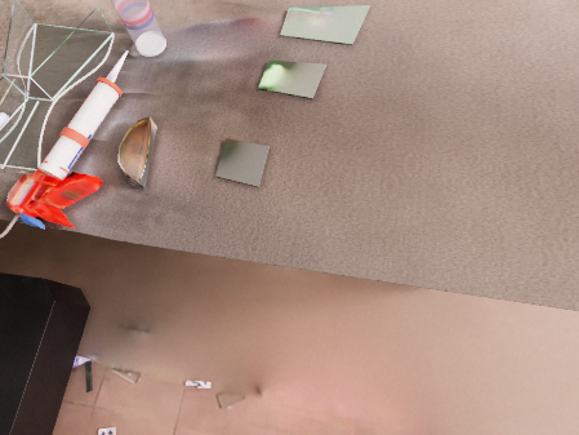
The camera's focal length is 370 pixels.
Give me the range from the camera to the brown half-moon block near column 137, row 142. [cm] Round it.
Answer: approx. 72 cm
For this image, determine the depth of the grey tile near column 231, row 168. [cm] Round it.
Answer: approx. 73 cm
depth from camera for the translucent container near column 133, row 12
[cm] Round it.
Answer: approx. 72 cm
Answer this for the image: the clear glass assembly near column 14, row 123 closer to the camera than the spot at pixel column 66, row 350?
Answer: yes
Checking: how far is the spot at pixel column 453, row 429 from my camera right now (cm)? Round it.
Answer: approx. 122 cm
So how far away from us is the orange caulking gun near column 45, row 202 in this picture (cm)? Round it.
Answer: approx. 69 cm
